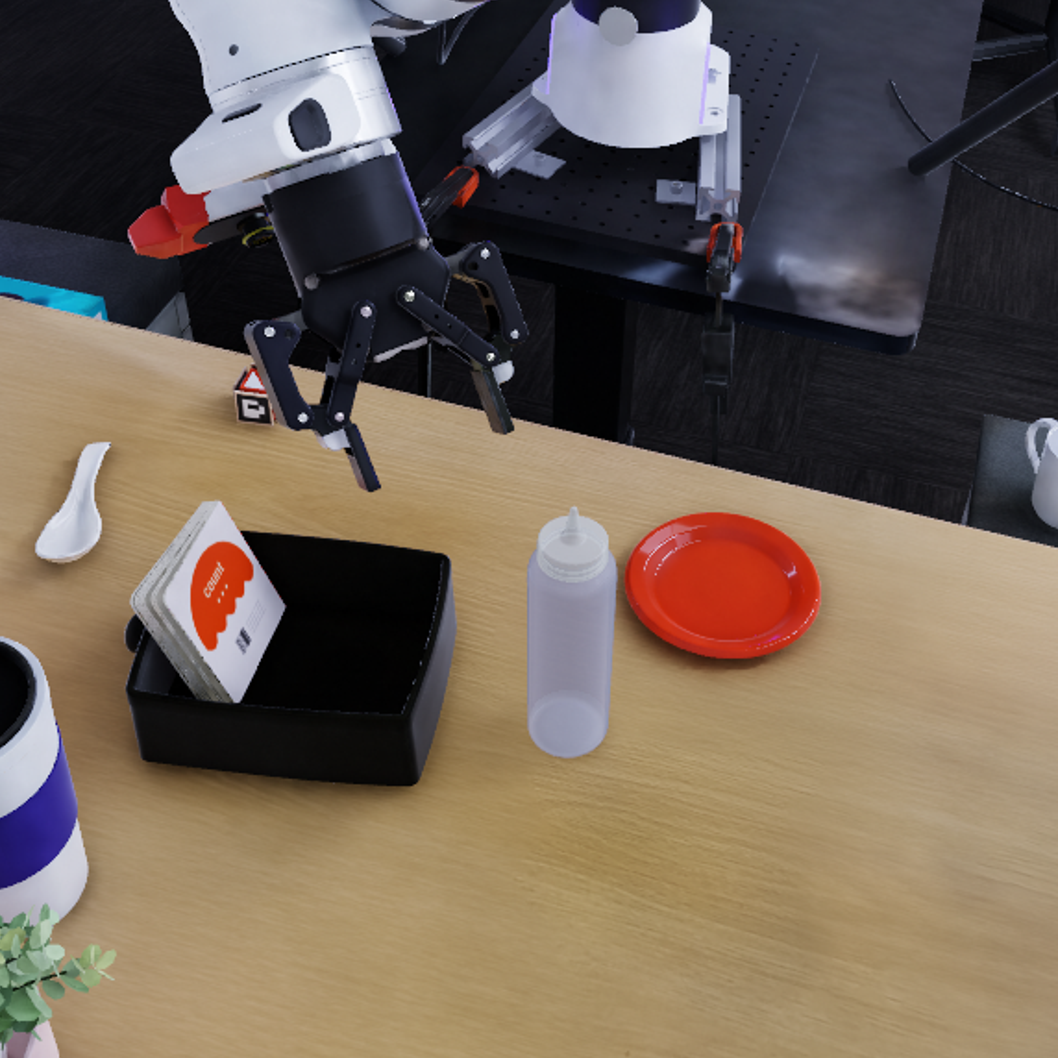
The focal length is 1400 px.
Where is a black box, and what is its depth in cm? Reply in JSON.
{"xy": [343, 685], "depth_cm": 89.1}
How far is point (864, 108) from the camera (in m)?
1.486
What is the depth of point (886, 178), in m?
1.381
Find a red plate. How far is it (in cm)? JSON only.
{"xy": [748, 613], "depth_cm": 96.9}
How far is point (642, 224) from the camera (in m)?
1.255
